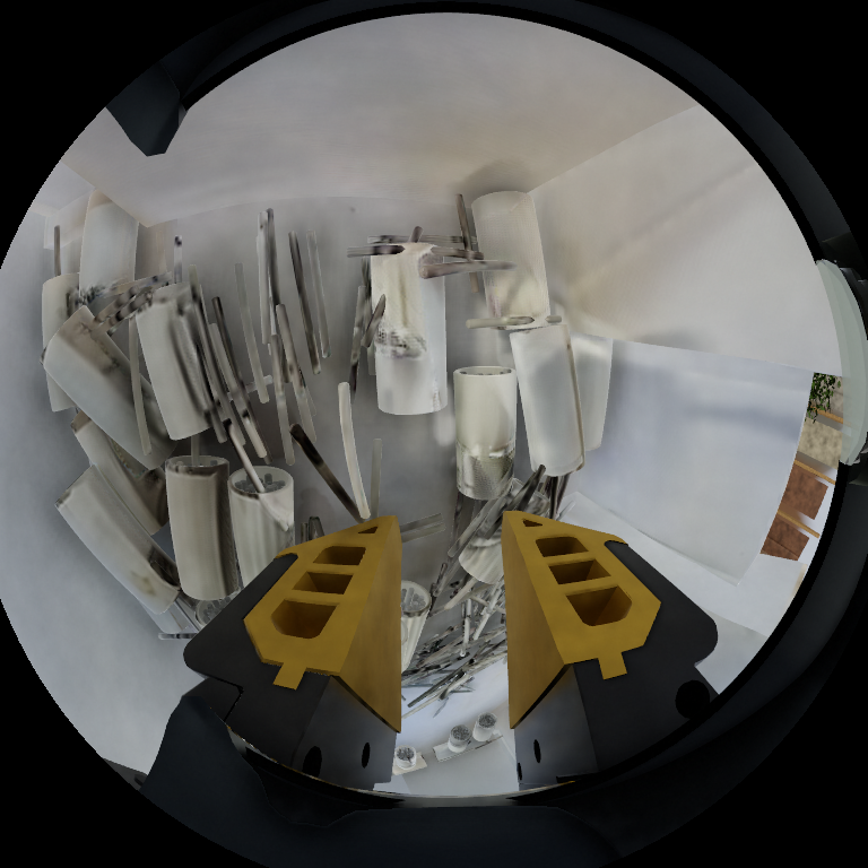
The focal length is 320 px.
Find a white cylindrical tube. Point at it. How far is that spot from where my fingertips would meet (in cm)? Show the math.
Where the fingertips would meet: pixel (450, 523), depth ≈ 9.5 cm
White cylindrical tube: pixel (492, 410), depth ≈ 9.4 cm
Ahead = object depth − fingertip depth = 9.4 − 9.5 = -0.1 cm
Right of the fingertips ≈ 1.2 cm
Down from the fingertips ≈ -3.4 cm
Straight-line distance = √(ahead² + right² + down²) = √((-0.1)² + 1.2² + (-3.4)²) = 3.6 cm
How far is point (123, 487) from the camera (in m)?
0.065
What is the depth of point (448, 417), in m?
0.113
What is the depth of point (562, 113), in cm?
3.6
